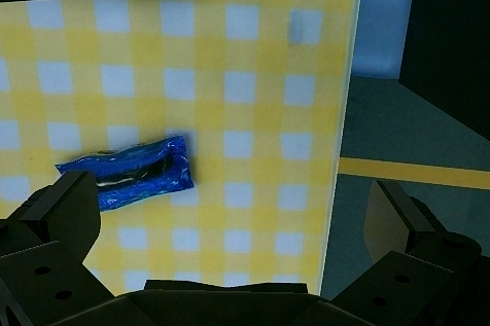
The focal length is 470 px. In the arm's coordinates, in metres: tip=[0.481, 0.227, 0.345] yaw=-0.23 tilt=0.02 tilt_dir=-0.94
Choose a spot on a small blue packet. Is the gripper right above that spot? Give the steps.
Small blue packet: pixel (144, 180)
Spot straight below the gripper: (237, 60)
Gap right in the picture ≈ -0.082 m
Gap up in the picture ≈ -0.102 m
Picture right, in the arm's axes = (cos(yaw), sin(yaw)) = (cos(-0.23), sin(-0.23)) = (0.974, -0.228)
Picture up, in the arm's axes = (-sin(yaw), cos(yaw)) = (0.228, 0.974)
Move = gap right * picture right + gap up * picture up = -0.082 * (0.974, -0.228) + (-0.102) * (0.228, 0.974) = (-0.103, -0.081) m
Target = tip + move = (0.481, 0.227) + (-0.103, -0.081) = (0.378, 0.146) m
Distance to move = sqrt((-0.103)^2 + (-0.081)^2) = 0.131 m
Lined up (within 0.02 m)? 0.131 >= 0.02, so no
